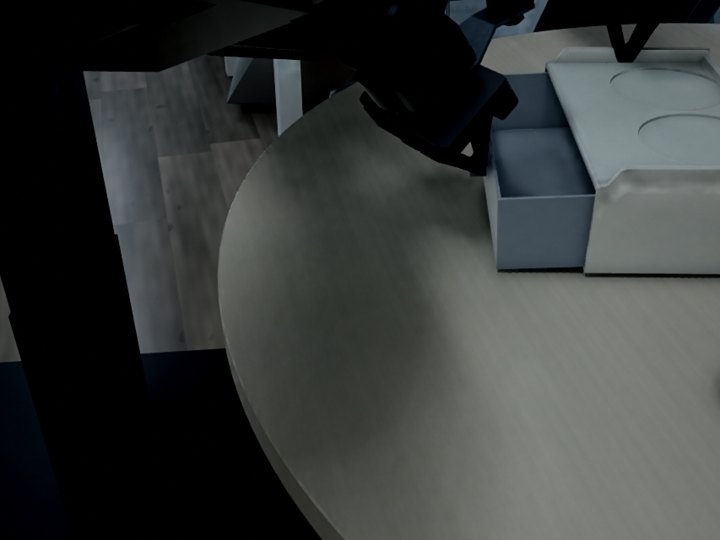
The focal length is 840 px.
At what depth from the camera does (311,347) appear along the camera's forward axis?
0.539m

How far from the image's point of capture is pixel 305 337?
547mm

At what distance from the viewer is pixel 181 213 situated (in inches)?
84.81

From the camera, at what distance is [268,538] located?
40.11 inches

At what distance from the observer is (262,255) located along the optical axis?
2.072ft

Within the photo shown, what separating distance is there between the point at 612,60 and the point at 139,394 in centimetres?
64.6

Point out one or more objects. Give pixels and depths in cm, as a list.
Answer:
- drawer box (637,190): 55.9 cm

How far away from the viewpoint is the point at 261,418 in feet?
1.591

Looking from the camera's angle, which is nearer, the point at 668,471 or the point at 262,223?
the point at 668,471

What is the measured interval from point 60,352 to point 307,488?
1.571ft

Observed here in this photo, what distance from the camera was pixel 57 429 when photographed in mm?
892

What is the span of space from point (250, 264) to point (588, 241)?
243mm

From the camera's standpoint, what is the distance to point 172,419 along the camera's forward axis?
3.908 feet

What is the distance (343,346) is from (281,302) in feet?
0.216

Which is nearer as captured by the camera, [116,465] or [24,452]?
[116,465]

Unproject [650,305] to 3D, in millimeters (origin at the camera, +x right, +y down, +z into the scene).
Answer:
(198, 24, 570)

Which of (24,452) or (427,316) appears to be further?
(24,452)

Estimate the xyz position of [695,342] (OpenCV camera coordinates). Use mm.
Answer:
(214, 46, 535)
